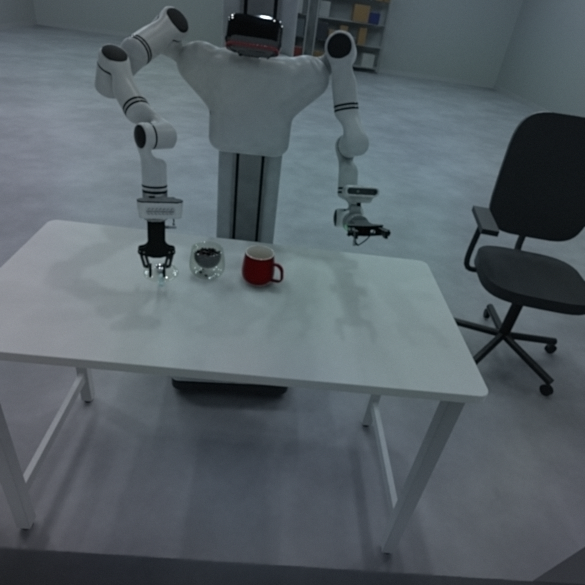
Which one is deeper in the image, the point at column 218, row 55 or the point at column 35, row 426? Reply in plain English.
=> Of the point at column 35, row 426 and the point at column 218, row 55, the more remote from the camera is the point at column 35, row 426.
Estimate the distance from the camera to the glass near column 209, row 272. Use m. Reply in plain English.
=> The distance from the camera to the glass near column 209, row 272 comes out to 1.23 metres.
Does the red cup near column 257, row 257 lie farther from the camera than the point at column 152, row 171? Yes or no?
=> Yes.
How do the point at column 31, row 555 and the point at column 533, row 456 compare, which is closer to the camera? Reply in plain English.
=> Measured from the camera, the closer of the point at column 31, row 555 and the point at column 533, row 456 is the point at column 31, row 555.
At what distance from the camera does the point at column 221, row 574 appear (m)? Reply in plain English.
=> Measured from the camera, the point at column 221, row 574 is 1.34 metres away.
